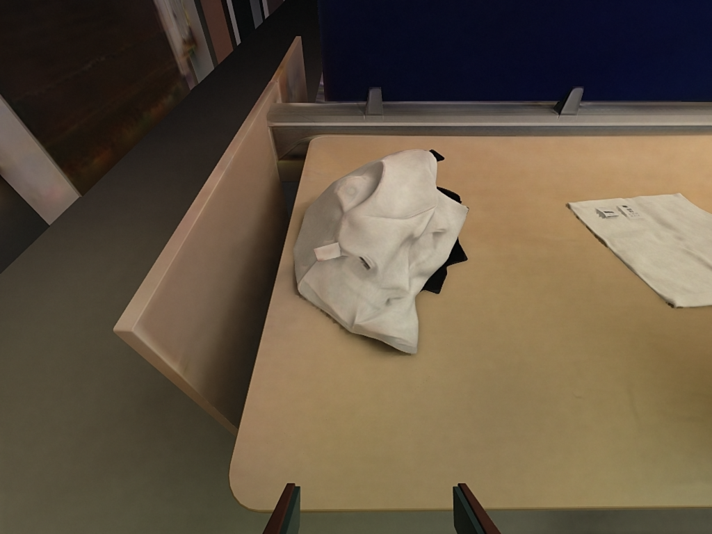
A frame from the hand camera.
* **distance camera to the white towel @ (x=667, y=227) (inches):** 25.5
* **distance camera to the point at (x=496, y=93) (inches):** 34.9
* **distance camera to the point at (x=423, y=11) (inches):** 29.4
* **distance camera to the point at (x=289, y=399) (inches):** 16.2
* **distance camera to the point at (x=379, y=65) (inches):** 32.8
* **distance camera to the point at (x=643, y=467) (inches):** 14.1
